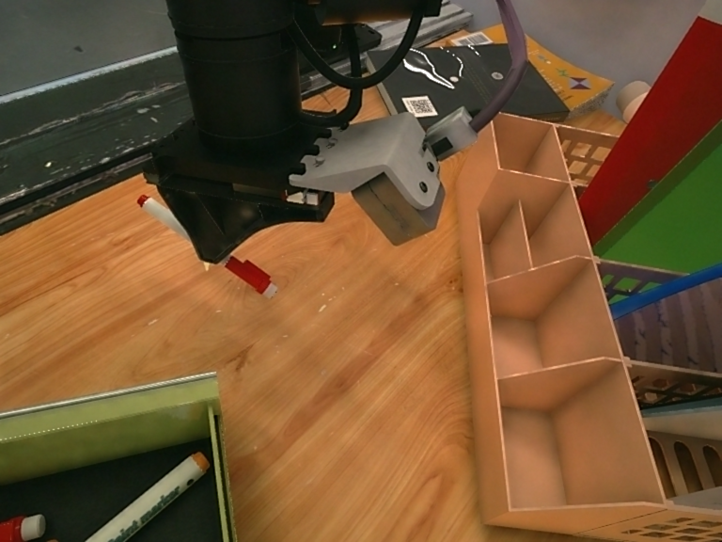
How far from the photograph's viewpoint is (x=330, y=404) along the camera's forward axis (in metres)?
0.328

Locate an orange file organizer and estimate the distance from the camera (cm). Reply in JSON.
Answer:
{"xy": [517, 208], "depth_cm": 39.5}

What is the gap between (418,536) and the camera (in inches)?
11.33

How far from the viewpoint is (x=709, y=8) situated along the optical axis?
26.4 centimetres

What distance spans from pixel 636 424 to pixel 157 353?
307 millimetres

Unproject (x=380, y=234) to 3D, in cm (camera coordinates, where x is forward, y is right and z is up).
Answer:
(43.2, 1.8, 3.4)

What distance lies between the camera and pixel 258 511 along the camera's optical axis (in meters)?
0.281

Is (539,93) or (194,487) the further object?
(539,93)

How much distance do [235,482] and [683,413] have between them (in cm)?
27.0

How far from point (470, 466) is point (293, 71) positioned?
0.272m

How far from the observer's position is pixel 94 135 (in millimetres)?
439

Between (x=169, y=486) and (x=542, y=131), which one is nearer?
(x=169, y=486)

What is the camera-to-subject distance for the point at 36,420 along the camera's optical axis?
8.48 inches

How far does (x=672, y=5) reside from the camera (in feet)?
1.904

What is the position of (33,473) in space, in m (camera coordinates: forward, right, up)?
(0.247, -0.174, -0.107)

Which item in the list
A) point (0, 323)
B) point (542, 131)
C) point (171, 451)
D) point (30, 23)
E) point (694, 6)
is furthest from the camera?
point (694, 6)

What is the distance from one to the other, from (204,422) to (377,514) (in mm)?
123

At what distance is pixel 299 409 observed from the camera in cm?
32.2
